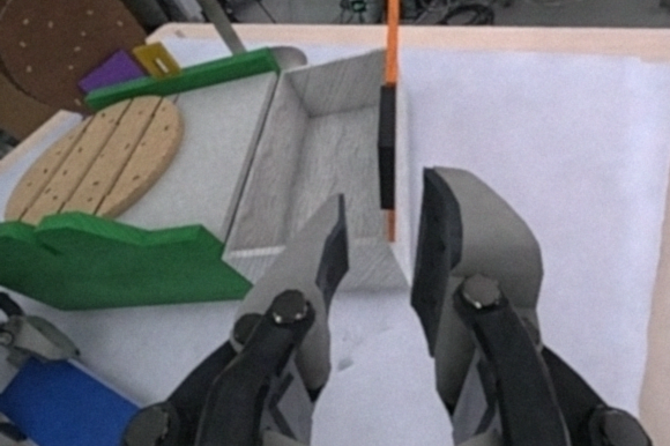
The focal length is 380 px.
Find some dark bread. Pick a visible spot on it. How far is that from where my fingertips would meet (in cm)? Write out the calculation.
Where the fingertips would meet: pixel (379, 201), depth: about 13.0 cm
Dark bread: pixel (95, 28), depth: about 51.9 cm
Forward = object depth - fingertip depth = 51.9 - 13.0 = 38.9 cm
Right of the fingertips: about -37.6 cm
Down from the fingertips: about -21.9 cm
Total distance = sqrt(forward^2 + right^2 + down^2) = sqrt(38.9^2 + (-37.6)^2 + (-21.9)^2) = 58.4 cm
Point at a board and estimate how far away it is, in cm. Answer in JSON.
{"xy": [87, 248], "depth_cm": 25.5}
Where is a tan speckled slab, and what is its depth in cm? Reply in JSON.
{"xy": [101, 133], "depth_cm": 37.3}
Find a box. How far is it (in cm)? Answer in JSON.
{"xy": [317, 136], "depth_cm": 40.7}
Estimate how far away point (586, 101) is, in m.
0.34
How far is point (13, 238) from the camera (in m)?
0.25
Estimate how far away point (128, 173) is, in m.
0.32
